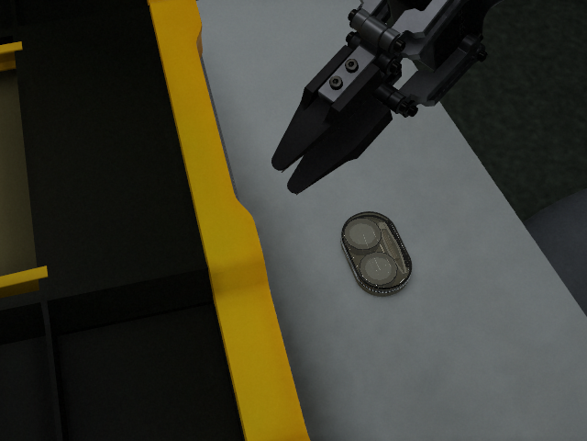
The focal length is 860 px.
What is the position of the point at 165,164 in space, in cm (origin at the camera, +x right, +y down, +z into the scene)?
(-4.5, -2.0, 30.4)

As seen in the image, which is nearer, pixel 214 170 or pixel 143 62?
pixel 214 170

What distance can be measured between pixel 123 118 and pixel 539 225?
2.870 feet

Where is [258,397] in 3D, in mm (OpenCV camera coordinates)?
(-11, 55, 267)

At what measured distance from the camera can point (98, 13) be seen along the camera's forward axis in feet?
1.17

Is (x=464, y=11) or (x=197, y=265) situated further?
(x=464, y=11)

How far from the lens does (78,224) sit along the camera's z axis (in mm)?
290

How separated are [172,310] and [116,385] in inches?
1.19

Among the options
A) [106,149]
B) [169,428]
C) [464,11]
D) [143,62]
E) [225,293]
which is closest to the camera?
[169,428]

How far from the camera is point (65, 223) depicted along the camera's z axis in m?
0.29

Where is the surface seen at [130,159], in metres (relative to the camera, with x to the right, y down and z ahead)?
(-0.058, -0.022, 0.305)

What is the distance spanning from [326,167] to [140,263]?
14.3 centimetres

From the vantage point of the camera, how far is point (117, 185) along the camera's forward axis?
299mm

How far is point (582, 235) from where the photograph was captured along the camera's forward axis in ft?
3.54

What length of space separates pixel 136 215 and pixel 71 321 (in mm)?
41

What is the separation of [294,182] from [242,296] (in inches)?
5.07

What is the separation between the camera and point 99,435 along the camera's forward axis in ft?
0.86

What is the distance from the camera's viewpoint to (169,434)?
0.862ft

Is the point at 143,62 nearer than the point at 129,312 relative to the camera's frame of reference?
No

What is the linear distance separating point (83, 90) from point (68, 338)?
0.10 metres

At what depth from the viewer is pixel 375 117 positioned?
1.330 feet

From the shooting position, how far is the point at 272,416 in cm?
26.4

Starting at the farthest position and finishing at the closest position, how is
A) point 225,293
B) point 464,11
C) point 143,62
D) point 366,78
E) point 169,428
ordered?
point 464,11, point 366,78, point 143,62, point 225,293, point 169,428
